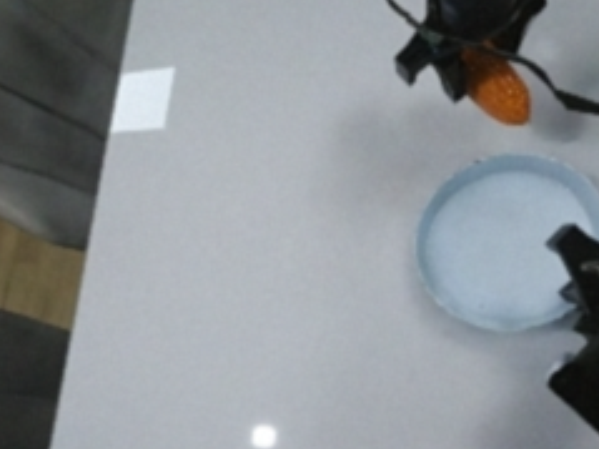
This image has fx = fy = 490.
Estimate the camera's range to pixel (469, 201). Reply in plain English. 51.3 cm.
Find the distance between pixel (575, 101) and pixel (555, 176). Reply in plain English. That's roughly 12.5 cm.
Tell me if pixel (487, 196) is farther away than pixel (8, 141). no
